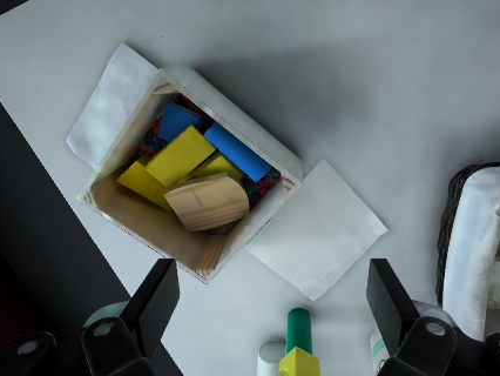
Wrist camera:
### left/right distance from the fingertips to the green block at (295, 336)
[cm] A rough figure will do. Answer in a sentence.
The sideways correction needed to align the end effector with the green block at (295, 336) is 2cm right.

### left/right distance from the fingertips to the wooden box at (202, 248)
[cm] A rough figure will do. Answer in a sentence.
The sideways correction needed to align the end effector with the wooden box at (202, 248) is 7cm left.

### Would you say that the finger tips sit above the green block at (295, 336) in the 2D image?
Yes.

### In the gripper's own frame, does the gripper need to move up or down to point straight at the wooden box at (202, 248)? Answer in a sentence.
In the gripper frame, the vertical direction toward the wooden box at (202, 248) is down.

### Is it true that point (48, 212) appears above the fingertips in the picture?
Yes.

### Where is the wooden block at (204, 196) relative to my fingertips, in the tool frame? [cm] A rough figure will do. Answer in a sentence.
The fingertips will meet the wooden block at (204, 196) after a gripper-frame move of 7cm left, 2cm down and 13cm forward.

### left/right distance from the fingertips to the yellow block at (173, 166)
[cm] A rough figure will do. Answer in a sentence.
The sideways correction needed to align the end effector with the yellow block at (173, 166) is 9cm left.

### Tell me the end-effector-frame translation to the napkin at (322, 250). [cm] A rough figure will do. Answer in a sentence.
The hand-frame displacement from the fingertips to the napkin at (322, 250) is 5cm right, 9cm down and 16cm forward.

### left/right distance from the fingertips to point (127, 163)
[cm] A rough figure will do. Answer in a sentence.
The sideways correction needed to align the end effector with point (127, 163) is 15cm left.

